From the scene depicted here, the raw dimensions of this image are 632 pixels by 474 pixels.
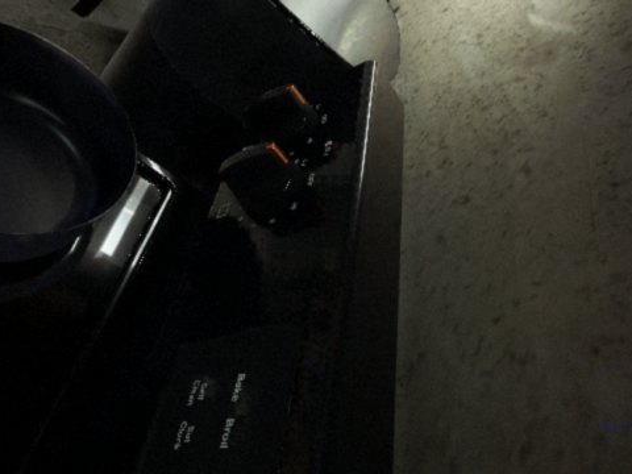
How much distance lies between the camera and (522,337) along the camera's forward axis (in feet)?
0.87

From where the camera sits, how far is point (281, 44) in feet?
1.45

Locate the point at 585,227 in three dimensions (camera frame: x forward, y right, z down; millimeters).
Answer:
(273, 170, -6)

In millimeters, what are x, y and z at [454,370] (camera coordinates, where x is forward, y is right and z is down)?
(288, 92, 88)

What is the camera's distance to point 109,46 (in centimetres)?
63.1

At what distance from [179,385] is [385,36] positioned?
0.48m

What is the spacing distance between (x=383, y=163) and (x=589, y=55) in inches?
7.72

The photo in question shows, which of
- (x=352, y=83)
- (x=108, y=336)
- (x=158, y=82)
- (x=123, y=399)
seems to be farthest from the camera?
(x=158, y=82)

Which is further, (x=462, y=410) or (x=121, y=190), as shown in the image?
(x=121, y=190)

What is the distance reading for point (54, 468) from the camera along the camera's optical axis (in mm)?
346

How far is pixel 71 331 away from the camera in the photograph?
1.329 feet

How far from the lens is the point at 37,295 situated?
15.66 inches

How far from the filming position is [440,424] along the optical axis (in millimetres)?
274

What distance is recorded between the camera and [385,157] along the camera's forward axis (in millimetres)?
335

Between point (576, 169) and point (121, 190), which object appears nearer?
point (576, 169)

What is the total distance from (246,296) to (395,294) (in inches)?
3.70

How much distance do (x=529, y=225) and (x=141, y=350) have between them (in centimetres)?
32.5

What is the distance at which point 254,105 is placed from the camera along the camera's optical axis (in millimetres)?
355

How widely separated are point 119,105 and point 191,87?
0.10 m

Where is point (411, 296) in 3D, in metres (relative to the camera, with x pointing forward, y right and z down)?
(0.356, 0.078, 0.049)

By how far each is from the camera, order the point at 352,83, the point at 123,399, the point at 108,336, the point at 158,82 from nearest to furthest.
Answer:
the point at 123,399 → the point at 352,83 → the point at 108,336 → the point at 158,82

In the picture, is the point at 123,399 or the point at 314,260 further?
the point at 123,399

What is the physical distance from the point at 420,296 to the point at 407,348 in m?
0.04
